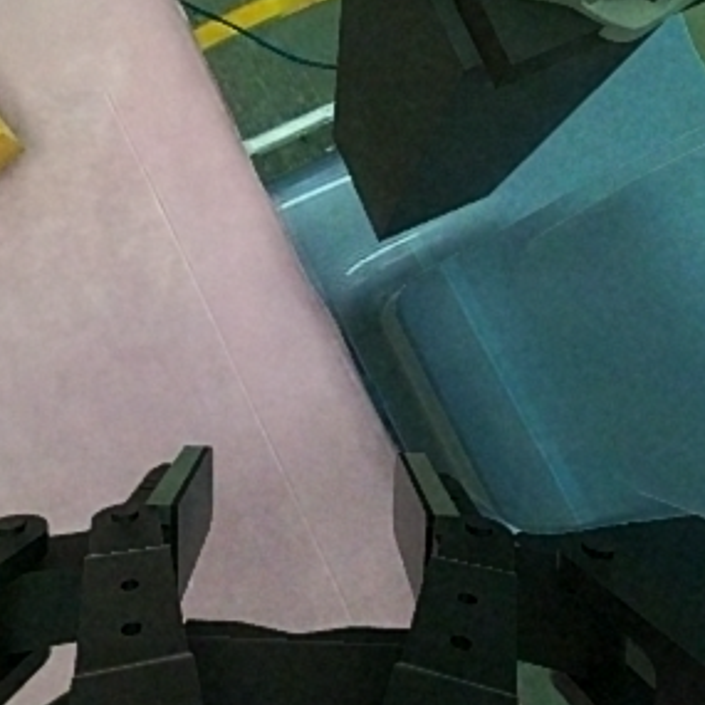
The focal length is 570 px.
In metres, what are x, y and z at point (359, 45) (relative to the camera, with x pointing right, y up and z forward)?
(0.002, 0.233, 0.414)

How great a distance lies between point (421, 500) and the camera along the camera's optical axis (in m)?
0.121

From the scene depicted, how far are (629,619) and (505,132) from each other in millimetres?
400

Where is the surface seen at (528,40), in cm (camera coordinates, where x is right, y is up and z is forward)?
(7.7, 14.2, 25.6)

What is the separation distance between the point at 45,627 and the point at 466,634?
71mm

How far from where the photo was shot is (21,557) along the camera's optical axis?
0.297ft

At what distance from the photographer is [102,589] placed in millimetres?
74

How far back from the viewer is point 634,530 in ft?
1.893

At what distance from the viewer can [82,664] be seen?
0.061 metres

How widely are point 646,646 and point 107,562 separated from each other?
0.249 feet

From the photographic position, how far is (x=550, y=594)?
0.333 ft

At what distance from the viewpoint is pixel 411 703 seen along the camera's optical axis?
57 millimetres

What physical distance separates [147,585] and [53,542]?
1.52 inches

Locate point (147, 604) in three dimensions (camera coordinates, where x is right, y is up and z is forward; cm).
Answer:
(-2.6, -3.1, 7.2)

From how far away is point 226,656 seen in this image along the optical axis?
0.073m

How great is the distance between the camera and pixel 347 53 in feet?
1.487
